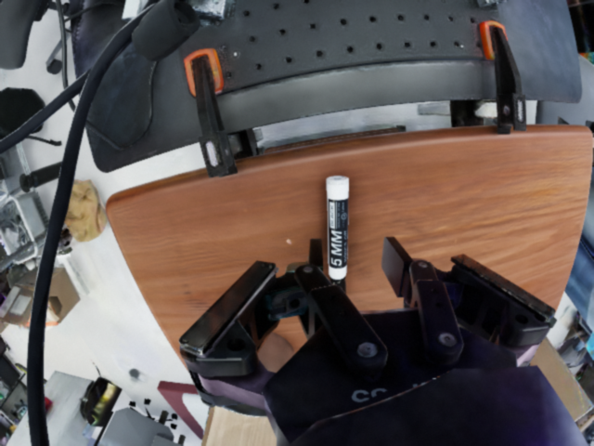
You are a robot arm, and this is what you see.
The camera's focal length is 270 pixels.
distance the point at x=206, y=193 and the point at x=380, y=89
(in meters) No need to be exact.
0.18 m
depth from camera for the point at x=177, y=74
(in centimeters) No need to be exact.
21 cm
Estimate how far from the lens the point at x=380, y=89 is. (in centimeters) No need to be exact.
21 cm
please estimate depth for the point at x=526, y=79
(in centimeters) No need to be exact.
19 cm
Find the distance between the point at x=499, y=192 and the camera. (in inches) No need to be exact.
9 in
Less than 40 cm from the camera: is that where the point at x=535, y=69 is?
yes
